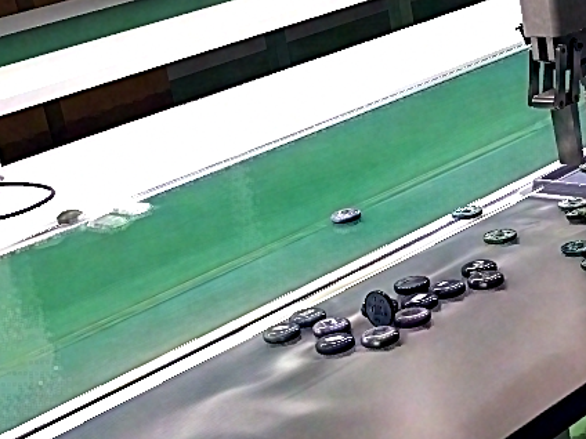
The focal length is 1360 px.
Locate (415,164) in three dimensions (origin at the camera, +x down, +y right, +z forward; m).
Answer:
(-0.057, 0.128, 1.434)

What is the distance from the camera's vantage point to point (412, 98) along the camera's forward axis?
175.1cm

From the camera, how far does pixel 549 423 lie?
827 mm

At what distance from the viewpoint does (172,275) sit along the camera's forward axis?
4.018 feet

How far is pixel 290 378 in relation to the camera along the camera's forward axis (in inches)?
37.05

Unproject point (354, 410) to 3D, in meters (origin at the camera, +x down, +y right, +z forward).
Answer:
(0.123, 0.039, 0.870)

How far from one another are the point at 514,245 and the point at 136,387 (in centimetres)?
34.3

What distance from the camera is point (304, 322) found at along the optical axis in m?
1.027

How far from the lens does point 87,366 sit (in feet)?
3.427

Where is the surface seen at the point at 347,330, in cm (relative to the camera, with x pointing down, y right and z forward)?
(8.2, 4.0, 100.2)

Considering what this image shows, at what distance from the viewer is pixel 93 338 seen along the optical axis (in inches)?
43.40

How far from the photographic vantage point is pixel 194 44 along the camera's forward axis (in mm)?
2583

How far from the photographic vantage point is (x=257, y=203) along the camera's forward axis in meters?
1.403
